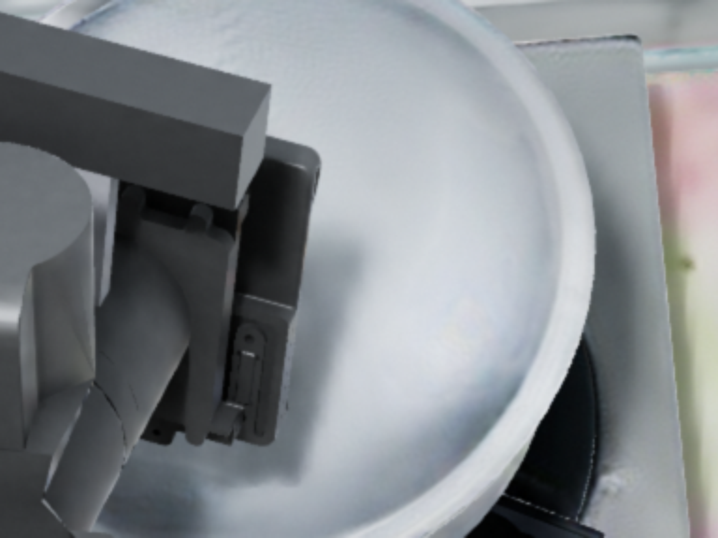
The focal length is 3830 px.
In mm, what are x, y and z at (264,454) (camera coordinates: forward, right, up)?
(1182, -29, -57)

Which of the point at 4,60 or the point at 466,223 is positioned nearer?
the point at 4,60

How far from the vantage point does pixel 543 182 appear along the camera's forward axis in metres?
1.223

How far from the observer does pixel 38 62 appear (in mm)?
1014

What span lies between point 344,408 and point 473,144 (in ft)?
0.323

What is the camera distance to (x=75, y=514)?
101.0cm

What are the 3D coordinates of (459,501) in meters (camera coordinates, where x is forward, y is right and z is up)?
(1.187, 0.031, -0.072)

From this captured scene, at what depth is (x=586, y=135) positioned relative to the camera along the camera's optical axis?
4.584ft

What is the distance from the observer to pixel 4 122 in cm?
101.9

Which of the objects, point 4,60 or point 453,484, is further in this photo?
point 453,484

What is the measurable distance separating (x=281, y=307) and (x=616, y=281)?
297 mm

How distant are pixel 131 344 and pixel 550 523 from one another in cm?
29.9

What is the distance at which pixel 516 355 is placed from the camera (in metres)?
1.201

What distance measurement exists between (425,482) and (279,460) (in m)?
0.046

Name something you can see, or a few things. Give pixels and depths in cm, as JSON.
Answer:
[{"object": "cooking pot", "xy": [464, 516], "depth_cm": 122.8}]

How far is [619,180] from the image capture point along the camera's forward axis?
4.560ft

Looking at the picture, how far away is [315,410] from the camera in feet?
3.884

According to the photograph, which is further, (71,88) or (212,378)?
(212,378)
